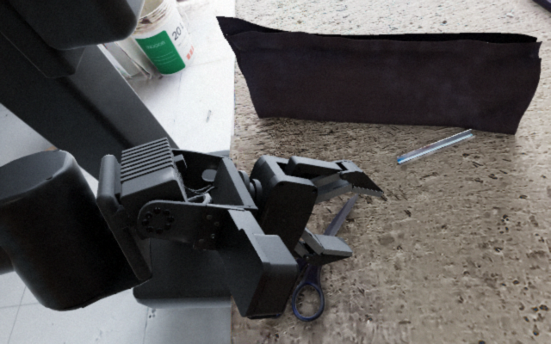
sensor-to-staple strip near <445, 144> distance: 61.2 cm
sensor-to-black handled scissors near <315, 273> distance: 54.7 cm
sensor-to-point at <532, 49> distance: 47.4 cm
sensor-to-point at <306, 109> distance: 68.1 cm
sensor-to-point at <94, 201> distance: 32.5 cm
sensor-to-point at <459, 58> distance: 50.7 cm
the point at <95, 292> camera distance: 32.5 cm
